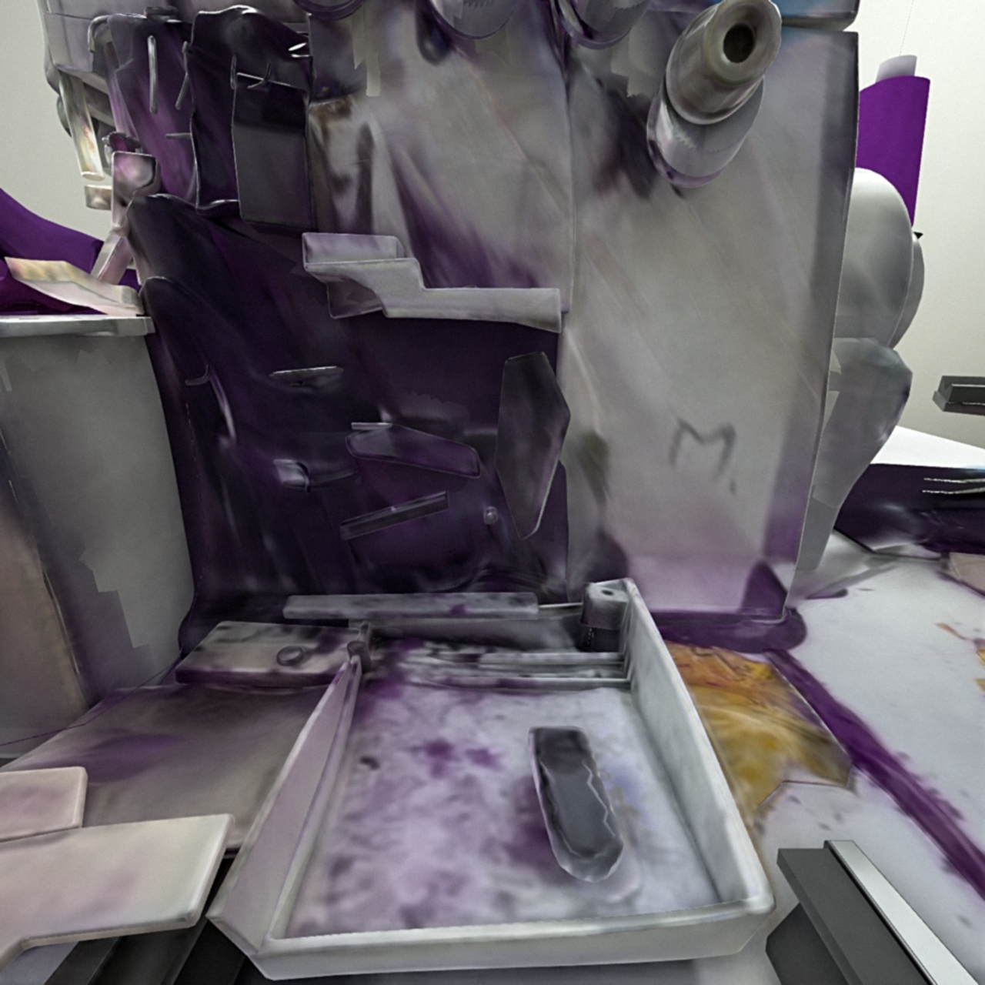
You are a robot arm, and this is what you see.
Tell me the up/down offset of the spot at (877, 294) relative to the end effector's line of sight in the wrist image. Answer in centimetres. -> up 11.2cm
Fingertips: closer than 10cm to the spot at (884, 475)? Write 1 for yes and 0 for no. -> 0
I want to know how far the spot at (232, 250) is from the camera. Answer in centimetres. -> 14.1cm
